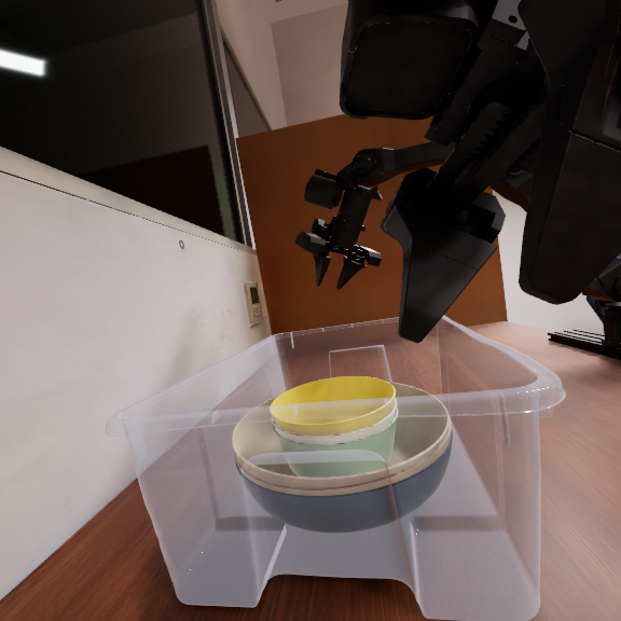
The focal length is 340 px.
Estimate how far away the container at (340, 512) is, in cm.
19.4
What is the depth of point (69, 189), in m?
0.398
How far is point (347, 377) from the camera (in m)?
0.375
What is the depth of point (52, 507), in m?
0.317
